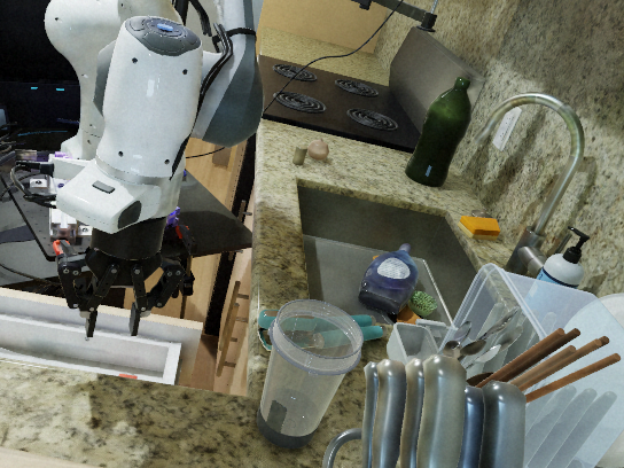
Operator: Which would the camera see as farther away: the knife seen at x=438, y=375 or the faucet seen at x=532, y=241?
Robot: faucet
Operator: What distance separates the clear cup seen at x=329, y=334 from the camera, in m? Digits only.
Robot: 0.67
Operator: Is pixel x=70, y=10 in excess of 2 meters from the lens? Write 1 for yes and 0 for no.
Robot: 0
Operator: Find the depth of pixel x=454, y=47. Use m. Digits only.
Robot: 1.96
Operator: distance from camera to pixel x=364, y=299, in m? Digits only.
Robot: 1.24
Operator: What depth would a depth sensor at the camera report for pixel x=208, y=196, in m? Digits only.
Robot: 1.41
